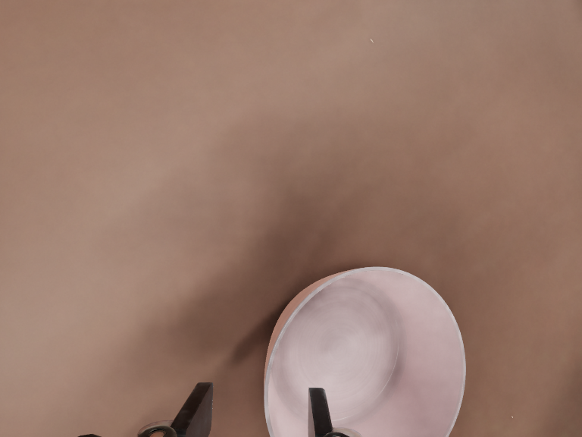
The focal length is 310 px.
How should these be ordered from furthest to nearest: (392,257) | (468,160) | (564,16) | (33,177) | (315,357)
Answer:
(564,16) > (468,160) > (392,257) > (315,357) > (33,177)

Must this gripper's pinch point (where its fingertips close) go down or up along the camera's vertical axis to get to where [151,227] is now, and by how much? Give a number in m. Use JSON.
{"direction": "up", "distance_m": 0.083}

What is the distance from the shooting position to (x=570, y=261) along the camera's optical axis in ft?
0.900

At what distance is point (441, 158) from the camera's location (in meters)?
0.239

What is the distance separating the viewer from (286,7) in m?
0.208

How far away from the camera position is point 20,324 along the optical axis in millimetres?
161

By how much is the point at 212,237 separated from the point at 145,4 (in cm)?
14.3

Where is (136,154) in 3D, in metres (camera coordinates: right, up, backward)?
(-0.089, 0.037, -0.179)

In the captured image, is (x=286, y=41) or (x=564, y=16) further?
(x=564, y=16)

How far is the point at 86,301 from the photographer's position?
170 mm

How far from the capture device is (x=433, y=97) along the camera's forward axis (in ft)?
0.785

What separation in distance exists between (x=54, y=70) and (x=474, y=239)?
301mm

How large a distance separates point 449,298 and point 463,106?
15.2 centimetres

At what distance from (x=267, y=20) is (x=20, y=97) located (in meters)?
0.150

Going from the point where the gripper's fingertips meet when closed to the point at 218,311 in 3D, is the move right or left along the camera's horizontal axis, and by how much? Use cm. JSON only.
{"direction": "left", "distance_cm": 3.1}

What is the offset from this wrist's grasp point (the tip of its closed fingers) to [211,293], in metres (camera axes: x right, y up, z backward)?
(-0.036, 0.043, -0.045)

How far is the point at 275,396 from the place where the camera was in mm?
181

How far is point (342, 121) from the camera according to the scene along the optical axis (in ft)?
0.711

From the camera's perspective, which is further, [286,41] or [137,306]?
[286,41]

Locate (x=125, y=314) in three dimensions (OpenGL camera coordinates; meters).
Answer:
(-0.094, -0.054, -0.175)

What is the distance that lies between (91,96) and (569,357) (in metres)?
0.414

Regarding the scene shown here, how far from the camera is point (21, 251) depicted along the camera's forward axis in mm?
162

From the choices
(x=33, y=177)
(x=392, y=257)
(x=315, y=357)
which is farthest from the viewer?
(x=392, y=257)

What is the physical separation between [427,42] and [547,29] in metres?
0.134

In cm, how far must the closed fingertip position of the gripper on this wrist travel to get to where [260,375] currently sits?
5.3

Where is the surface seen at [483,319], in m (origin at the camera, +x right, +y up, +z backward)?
(0.152, -0.080, -0.245)

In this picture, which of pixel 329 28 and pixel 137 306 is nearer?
pixel 137 306
